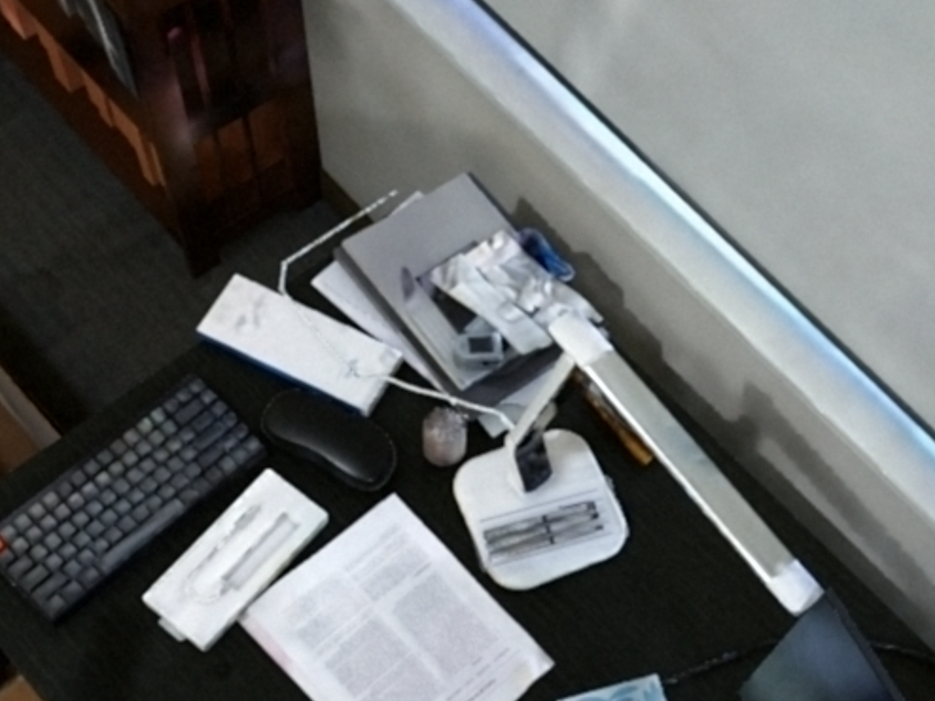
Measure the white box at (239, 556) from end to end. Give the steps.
Physical size ~ 21.3 cm
Edge pixels: (168, 630), (300, 494)
Apparent size = sqrt((300 - 168)**2 + (630 - 494)**2) = 190 px
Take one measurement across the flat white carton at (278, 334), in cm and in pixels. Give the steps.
Physical size ~ 24.2 cm
Edge pixels: (215, 304), (386, 386)
Apparent size = sqrt((386 - 215)**2 + (386 - 304)**2) = 190 px
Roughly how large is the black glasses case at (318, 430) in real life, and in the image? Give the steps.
Physical size ~ 17.0 cm
Edge pixels: (269, 403), (393, 471)
Apparent size = sqrt((393 - 269)**2 + (471 - 403)**2) = 141 px
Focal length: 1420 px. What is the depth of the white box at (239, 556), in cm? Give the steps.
Distance = focal length * physical size / apparent size = 1420 * 21.3 / 190 = 159.2 cm
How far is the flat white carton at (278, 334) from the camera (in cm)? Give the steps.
Distance = focal length * physical size / apparent size = 1420 * 24.2 / 190 = 180.9 cm
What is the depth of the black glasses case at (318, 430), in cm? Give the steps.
Distance = focal length * physical size / apparent size = 1420 * 17.0 / 141 = 171.2 cm
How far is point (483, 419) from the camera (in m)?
1.75
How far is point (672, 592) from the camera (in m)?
1.69
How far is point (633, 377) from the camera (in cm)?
135.1
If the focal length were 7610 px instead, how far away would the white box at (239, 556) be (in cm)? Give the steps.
Distance = focal length * physical size / apparent size = 7610 * 21.3 / 190 = 853.1 cm
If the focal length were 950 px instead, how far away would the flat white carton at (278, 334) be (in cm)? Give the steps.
Distance = focal length * physical size / apparent size = 950 * 24.2 / 190 = 121.0 cm
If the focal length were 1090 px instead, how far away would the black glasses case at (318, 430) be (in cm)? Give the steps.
Distance = focal length * physical size / apparent size = 1090 * 17.0 / 141 = 131.4 cm
